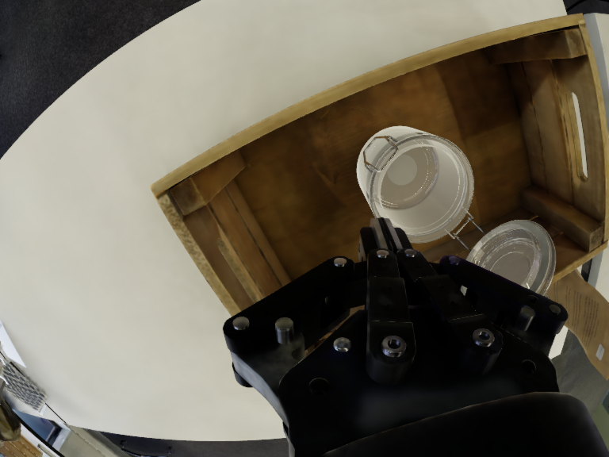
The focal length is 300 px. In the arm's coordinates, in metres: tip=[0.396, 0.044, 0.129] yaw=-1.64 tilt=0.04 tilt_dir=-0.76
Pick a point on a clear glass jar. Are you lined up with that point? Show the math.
Clear glass jar: pixel (427, 177)
Where the gripper would land: (348, 170)
Gap right in the picture ≈ 0.085 m
Gap up in the picture ≈ -0.004 m
Picture right, in the arm's axes = (cos(yaw), sin(yaw)) = (cos(-1.64), sin(-1.64)) = (-0.069, -0.998)
Picture up, in the arm's axes = (-sin(yaw), cos(yaw)) = (0.998, -0.069)
Move = gap right × picture right + gap up × picture up = 0.085 × (-0.069, -0.998) + (-0.004) × (0.998, -0.069) = (-0.010, -0.085) m
Target = tip + move = (0.396, 0.044) + (-0.010, -0.085) = (0.386, -0.041) m
Length of the move = √((-0.010)² + (-0.085)²) = 0.086 m
Lined up (within 0.02 m)? 0.086 ≥ 0.02, so no
